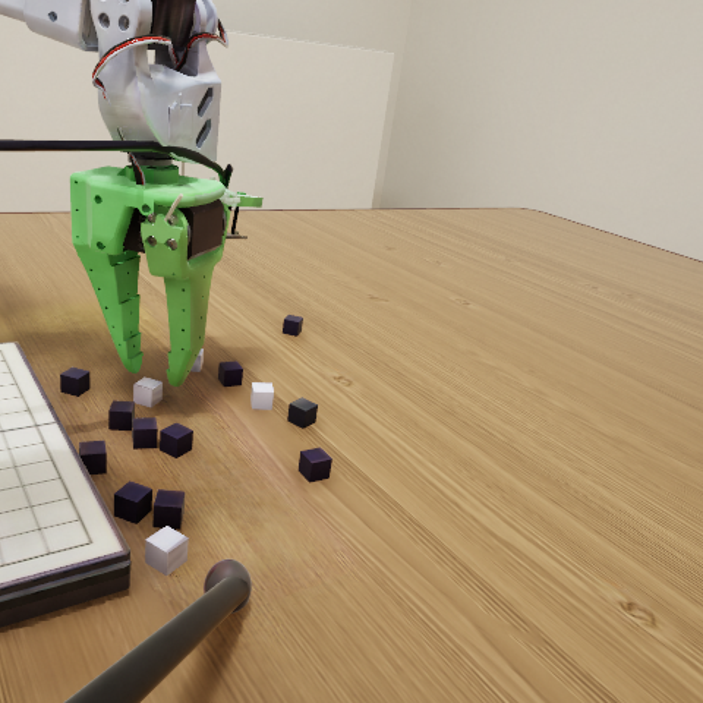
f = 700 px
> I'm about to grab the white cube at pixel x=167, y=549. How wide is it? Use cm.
1.7 centimeters.
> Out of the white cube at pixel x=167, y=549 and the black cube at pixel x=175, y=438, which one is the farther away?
The black cube.
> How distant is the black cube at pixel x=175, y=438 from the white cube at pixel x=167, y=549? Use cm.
7.6 centimeters.
